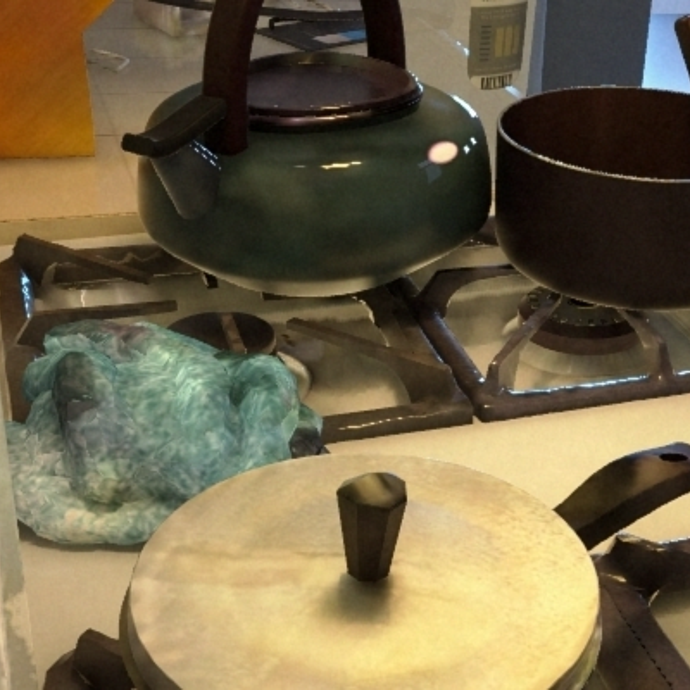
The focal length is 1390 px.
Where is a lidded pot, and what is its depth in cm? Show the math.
Pixel: (609, 511)
Endpoints: (622, 456), (652, 512)
Size in the image = √((652 - 622)² + (512 - 456)²) = 64 px
Real size ≈ 2.6 cm
Distance from the camera = focal length · real size / size in the image = 1390 · 2.6 / 64 = 56.5 cm
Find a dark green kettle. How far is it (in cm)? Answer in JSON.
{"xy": [375, 213], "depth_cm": 76.1}
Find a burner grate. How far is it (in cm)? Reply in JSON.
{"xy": [630, 585], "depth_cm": 60.4}
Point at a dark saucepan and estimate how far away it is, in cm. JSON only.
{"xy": [604, 211], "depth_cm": 77.5}
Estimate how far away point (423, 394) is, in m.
0.75
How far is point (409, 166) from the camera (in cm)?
76.7
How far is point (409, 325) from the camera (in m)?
0.82
